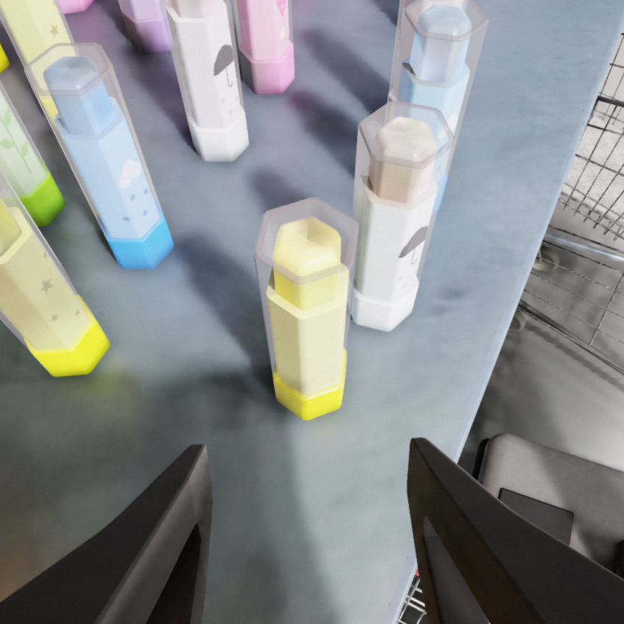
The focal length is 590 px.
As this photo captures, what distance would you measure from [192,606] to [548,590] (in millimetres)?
60

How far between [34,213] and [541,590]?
0.687ft

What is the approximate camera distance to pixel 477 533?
7.4 centimetres

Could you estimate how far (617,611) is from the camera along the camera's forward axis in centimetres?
5.7

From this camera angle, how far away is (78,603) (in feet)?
0.200

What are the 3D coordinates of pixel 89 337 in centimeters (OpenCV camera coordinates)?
(-6.9, 0.8, 18.1)

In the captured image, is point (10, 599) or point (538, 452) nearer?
point (10, 599)

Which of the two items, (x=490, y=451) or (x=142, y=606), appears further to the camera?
(x=490, y=451)

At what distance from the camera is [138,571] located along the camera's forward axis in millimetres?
69

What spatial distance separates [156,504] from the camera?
0.277 feet

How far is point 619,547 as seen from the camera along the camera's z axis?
3.777 feet

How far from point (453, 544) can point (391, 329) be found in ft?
0.379

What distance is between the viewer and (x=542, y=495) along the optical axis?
1.214 meters

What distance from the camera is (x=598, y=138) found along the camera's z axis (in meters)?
1.315

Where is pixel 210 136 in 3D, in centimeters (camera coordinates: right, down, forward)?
(-3.9, -6.8, 22.7)

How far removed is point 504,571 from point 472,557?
0.035 ft
